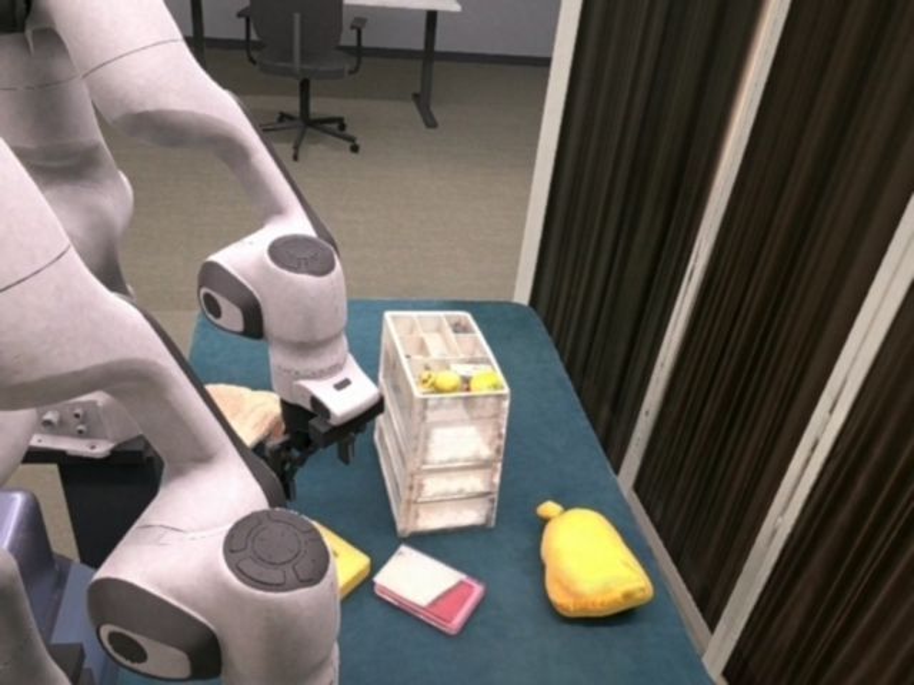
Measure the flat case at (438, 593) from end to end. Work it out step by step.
True size ≈ 12.9 cm
Edges: (385, 565), (472, 611)
Size in the image = sqrt((472 - 385)^2 + (611 - 565)^2) = 98 px
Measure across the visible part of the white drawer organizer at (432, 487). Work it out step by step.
True size ≈ 31.9 cm
Edges: (433, 531), (449, 311)
Size in the image = sqrt((449 - 433)^2 + (531 - 311)^2) = 221 px
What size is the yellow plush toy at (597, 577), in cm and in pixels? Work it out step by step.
True size ≈ 14.3 cm
Edges: (587, 509), (603, 614)
Size in the image = sqrt((603 - 587)^2 + (614 - 509)^2) = 106 px
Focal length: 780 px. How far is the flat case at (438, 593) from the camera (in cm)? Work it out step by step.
Depth = focal length * true size / size in the image = 780 * 12.9 / 98 = 102.7 cm
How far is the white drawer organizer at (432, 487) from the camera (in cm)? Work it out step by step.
Depth = focal length * true size / size in the image = 780 * 31.9 / 221 = 112.6 cm
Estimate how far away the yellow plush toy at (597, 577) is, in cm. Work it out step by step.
Depth = focal length * true size / size in the image = 780 * 14.3 / 106 = 105.2 cm
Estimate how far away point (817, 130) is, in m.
1.42
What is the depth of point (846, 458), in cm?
137.6
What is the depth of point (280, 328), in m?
0.82
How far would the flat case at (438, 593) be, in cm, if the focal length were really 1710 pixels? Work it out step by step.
Depth = focal length * true size / size in the image = 1710 * 12.9 / 98 = 225.1 cm
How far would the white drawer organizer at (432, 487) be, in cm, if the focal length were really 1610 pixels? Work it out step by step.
Depth = focal length * true size / size in the image = 1610 * 31.9 / 221 = 232.4 cm
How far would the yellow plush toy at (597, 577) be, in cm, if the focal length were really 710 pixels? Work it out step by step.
Depth = focal length * true size / size in the image = 710 * 14.3 / 106 = 95.8 cm
